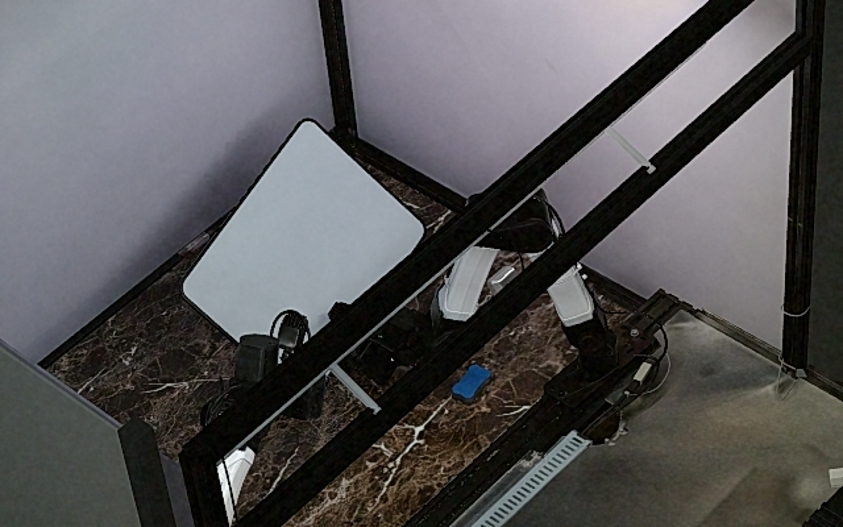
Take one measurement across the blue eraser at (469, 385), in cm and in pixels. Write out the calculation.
Real size ~ 7.1 cm
Edges: (458, 400), (484, 368)
Size in pixels = sqrt((484 - 458)**2 + (400 - 368)**2) = 41 px
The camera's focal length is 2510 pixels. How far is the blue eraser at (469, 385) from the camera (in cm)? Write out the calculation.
Distance = focal length * real size / size in pixels = 2510 * 7.1 / 41 = 434.7 cm
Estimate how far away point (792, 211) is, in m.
3.869
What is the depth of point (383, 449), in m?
4.095
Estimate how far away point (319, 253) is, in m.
4.236
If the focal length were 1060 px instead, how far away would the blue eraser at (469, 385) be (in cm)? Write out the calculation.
Distance = focal length * real size / size in pixels = 1060 * 7.1 / 41 = 183.6 cm
